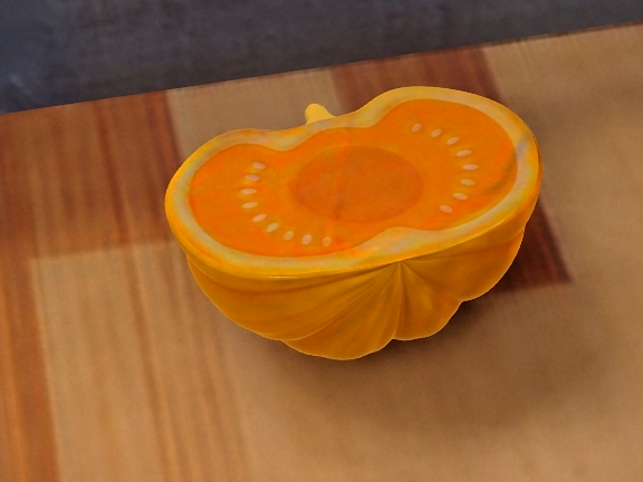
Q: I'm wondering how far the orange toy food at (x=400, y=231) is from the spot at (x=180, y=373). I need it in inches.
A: 2.0 in
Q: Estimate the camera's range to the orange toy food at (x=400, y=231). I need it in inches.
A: 14.1 in
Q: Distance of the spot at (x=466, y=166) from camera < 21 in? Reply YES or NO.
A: YES
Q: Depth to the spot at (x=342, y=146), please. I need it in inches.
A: 14.9 in
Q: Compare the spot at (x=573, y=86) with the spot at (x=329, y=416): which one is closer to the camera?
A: the spot at (x=329, y=416)
